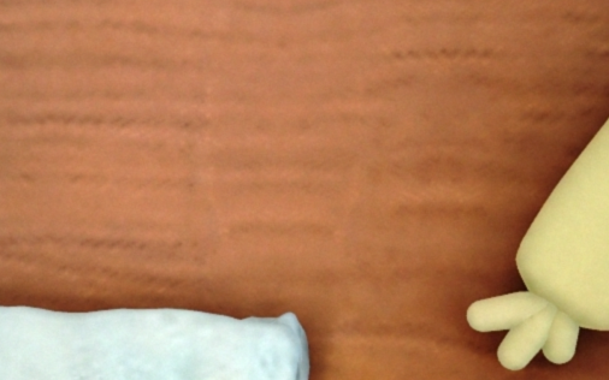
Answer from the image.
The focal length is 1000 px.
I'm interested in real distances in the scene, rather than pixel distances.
Q: Kindly provide the distance between the spot at column 71, row 154 and the spot at column 496, row 268.
A: 7.5cm.
Q: Estimate the distance from the camera to the spot at column 496, row 268.
A: 15.9cm.
Q: Depth reading at the spot at column 22, row 36?
A: 17.6cm.
